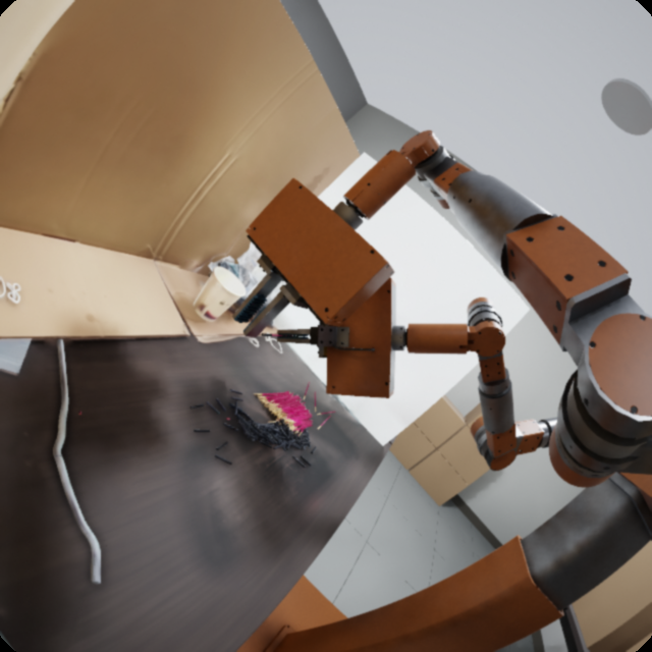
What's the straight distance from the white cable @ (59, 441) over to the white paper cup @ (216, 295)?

Roughly 38 cm

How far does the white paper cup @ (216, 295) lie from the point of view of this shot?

Roughly 52 cm

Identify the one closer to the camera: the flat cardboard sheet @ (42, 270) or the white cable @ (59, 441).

The white cable

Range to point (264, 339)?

Roughly 71 cm

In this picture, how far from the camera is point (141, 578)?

Roughly 16 cm

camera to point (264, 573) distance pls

Roughly 24 cm

